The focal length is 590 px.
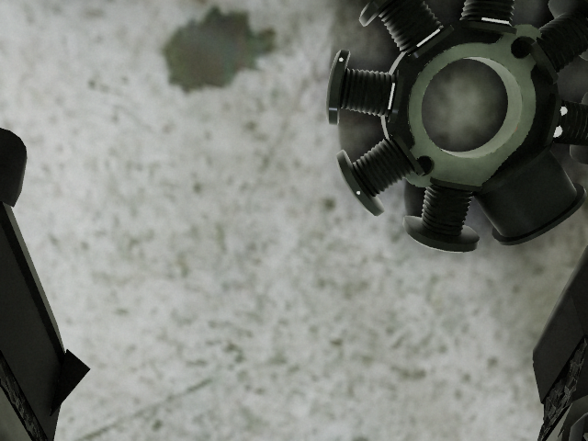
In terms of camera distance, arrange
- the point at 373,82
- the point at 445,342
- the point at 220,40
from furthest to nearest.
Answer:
the point at 445,342 > the point at 220,40 > the point at 373,82

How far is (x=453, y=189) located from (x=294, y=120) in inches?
2.25

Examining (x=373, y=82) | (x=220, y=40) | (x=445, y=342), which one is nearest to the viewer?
(x=373, y=82)

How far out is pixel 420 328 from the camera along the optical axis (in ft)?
0.69

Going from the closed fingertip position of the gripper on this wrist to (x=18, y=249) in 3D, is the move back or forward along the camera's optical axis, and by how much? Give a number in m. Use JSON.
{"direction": "back", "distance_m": 0.026}

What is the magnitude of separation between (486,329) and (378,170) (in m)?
0.08

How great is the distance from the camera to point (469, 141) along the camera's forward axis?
0.640 feet

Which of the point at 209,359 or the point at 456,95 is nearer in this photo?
the point at 456,95

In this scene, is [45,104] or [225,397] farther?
[225,397]

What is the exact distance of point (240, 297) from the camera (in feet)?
0.70

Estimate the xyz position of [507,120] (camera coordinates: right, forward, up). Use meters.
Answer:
(0.066, 0.183, 0.031)

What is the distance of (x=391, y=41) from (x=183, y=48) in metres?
0.07

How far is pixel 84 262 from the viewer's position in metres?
0.21

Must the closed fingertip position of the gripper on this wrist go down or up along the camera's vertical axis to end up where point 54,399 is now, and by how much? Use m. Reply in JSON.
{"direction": "down", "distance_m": 0.038}

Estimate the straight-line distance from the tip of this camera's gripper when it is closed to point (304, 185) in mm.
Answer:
71

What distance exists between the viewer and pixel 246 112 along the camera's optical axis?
19.7cm

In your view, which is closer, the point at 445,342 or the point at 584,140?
the point at 584,140

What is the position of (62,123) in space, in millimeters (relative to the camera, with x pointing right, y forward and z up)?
(-78, 201, 33)

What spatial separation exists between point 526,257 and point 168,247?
124mm

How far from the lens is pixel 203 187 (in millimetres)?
203

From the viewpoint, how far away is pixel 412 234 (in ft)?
0.59

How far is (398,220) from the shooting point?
20.3 cm

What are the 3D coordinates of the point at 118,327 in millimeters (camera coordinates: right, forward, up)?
(-64, 217, -39)

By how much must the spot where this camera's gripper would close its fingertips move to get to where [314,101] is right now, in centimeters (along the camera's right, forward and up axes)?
(0.4, 6.4, 3.6)

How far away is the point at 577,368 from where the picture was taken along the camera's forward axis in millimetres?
96

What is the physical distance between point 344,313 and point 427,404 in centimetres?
4.7

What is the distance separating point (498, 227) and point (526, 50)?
52mm
